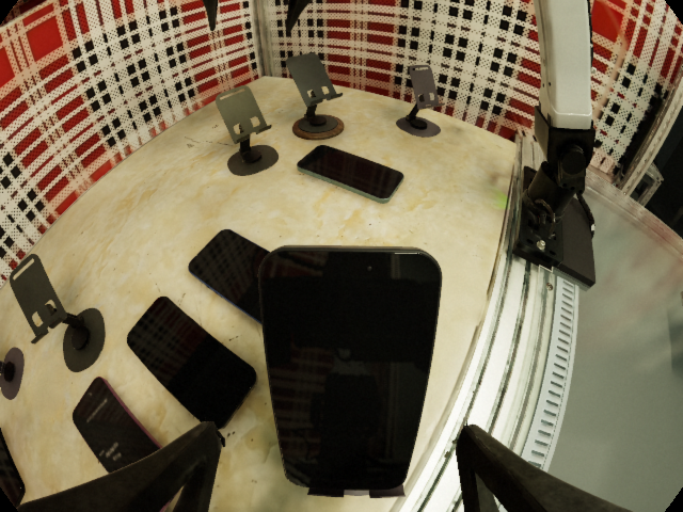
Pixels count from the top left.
Of the black phone located at (334,400) and the round phone stand located at (427,86), which lies nearer to the camera?
A) the round phone stand
B) the black phone
Answer:
B
What's the depth of the black smartphone located at (161,344) in this frame?
A) 0.23 meters
B) 0.15 meters
Answer:
A
Can you see whether point (349,253) or point (386,16) is farther from the camera?
A) point (349,253)
B) point (386,16)
Answer:
B
is point (275,149) closer than 0.3 meters to the camera
A) Yes
B) No
Answer:
B
Give the depth of point (109,326) relative to the camera.
A) 0.06 meters
B) 0.09 meters
C) 0.25 meters
D) 0.15 meters
Answer:
C
quick q: point (218,216) under 0.2 meters from the cam?
A) Yes
B) No
Answer:
B
For point (508,451) and point (327,95), which is farther from the camera?
A) point (327,95)
B) point (508,451)
Answer:
A
